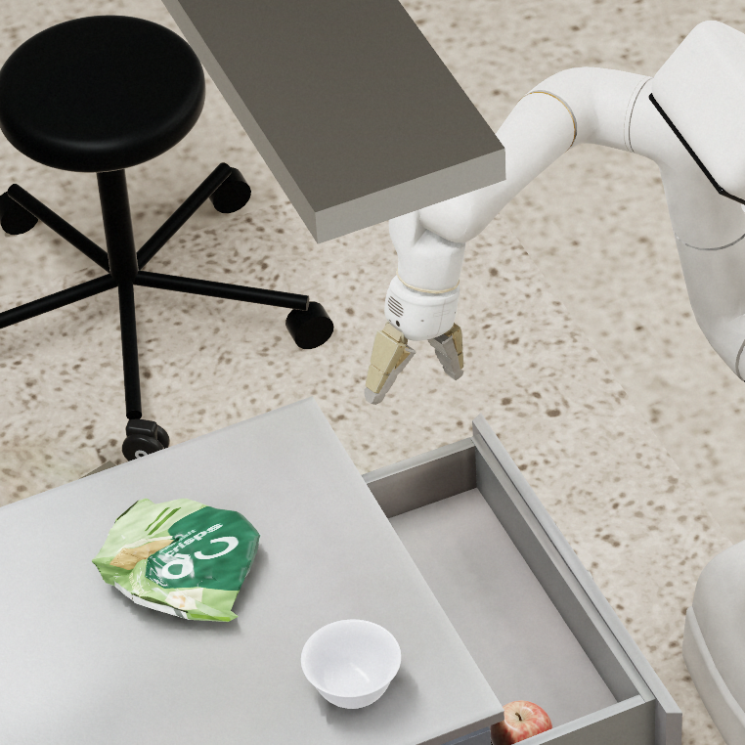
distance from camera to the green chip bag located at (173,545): 4.41 m.
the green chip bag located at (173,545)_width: 0.19 m.
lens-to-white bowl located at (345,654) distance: 4.31 m.
